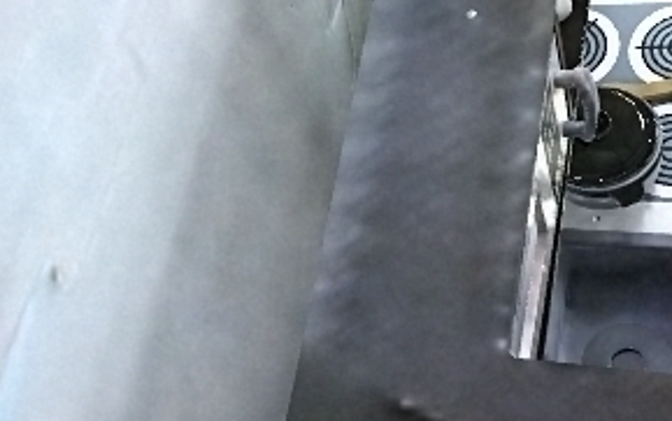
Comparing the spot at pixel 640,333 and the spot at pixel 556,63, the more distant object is the spot at pixel 640,333.
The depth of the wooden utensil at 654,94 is 1.111 m.
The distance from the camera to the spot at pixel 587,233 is 1.070 m.
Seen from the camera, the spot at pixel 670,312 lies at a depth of 1.077 m.
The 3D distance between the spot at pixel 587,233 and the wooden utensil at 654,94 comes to 0.180 m.
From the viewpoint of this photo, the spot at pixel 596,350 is 1.081 m away.
